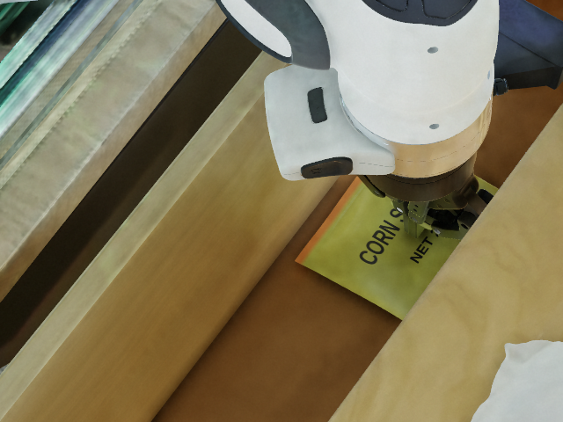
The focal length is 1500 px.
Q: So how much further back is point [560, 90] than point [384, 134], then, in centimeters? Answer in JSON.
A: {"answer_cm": 27.9}
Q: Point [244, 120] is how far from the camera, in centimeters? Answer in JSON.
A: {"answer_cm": 95.2}
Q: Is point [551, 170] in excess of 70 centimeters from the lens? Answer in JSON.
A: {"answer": true}
